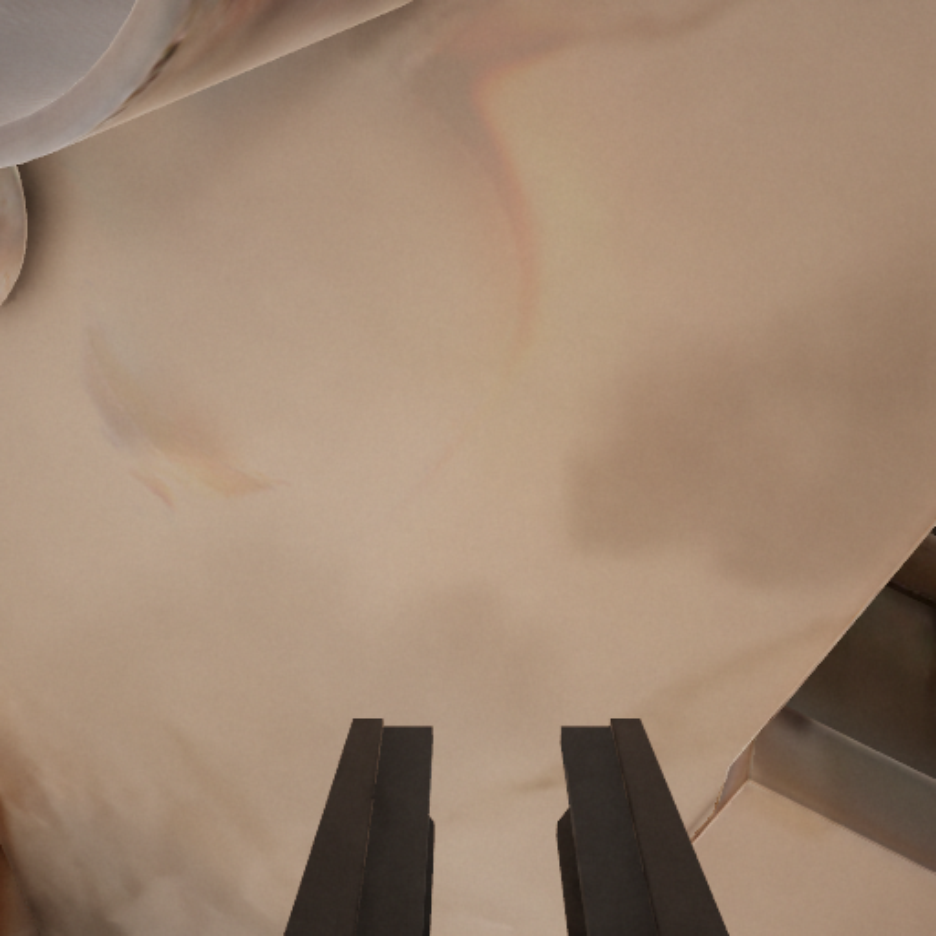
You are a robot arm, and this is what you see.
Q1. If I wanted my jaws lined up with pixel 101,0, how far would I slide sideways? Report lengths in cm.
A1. left: 5.6

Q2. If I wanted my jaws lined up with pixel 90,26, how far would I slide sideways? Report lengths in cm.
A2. left: 5.5

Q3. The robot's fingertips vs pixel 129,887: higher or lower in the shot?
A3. higher

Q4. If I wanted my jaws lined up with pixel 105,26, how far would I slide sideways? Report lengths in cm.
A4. left: 5.4

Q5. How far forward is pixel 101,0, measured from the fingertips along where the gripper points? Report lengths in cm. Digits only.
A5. 3.2

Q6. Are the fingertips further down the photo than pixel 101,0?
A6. yes

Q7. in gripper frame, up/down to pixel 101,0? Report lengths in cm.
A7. up: 11.2

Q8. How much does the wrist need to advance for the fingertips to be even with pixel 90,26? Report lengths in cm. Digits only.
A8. 2.3

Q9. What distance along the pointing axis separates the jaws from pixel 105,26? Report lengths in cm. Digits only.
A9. 2.5

